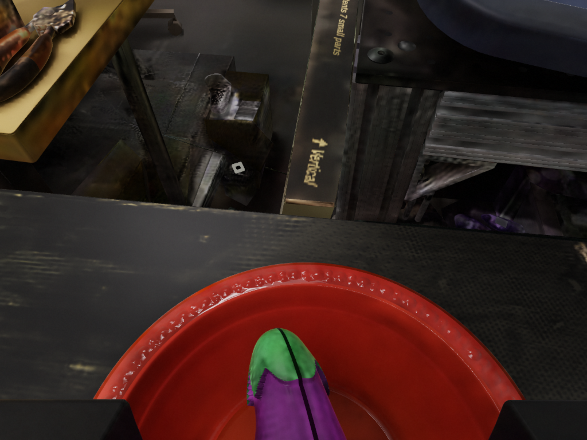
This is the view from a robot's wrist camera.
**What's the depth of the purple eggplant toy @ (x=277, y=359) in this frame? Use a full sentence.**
From where the picture was taken, the purple eggplant toy @ (x=277, y=359) is about 143 mm away.

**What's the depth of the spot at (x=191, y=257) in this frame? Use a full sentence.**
From where the picture was taken, the spot at (x=191, y=257) is about 255 mm away.

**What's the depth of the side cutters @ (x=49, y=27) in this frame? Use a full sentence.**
From where the picture was taken, the side cutters @ (x=49, y=27) is about 345 mm away.

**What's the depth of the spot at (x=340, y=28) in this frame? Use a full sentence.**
From where the picture was taken, the spot at (x=340, y=28) is about 537 mm away.

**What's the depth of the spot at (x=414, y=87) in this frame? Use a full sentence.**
From where the picture was taken, the spot at (x=414, y=87) is about 246 mm away.

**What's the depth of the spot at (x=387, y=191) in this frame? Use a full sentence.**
From where the picture was taken, the spot at (x=387, y=191) is about 326 mm away.

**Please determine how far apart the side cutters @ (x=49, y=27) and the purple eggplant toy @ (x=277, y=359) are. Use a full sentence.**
The real-world distance between the side cutters @ (x=49, y=27) and the purple eggplant toy @ (x=277, y=359) is approximately 352 mm.

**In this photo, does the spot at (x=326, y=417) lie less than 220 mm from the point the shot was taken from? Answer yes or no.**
yes

